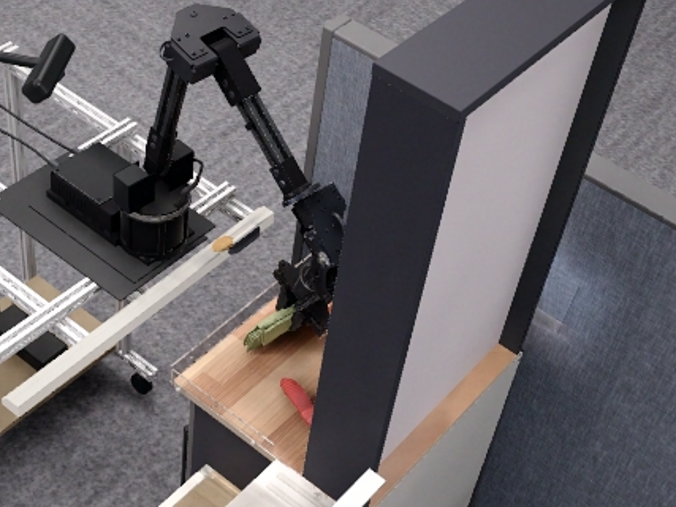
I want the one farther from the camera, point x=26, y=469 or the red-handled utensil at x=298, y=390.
point x=26, y=469
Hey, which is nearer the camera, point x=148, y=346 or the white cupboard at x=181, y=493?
white cupboard at x=181, y=493
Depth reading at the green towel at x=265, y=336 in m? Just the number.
1.42
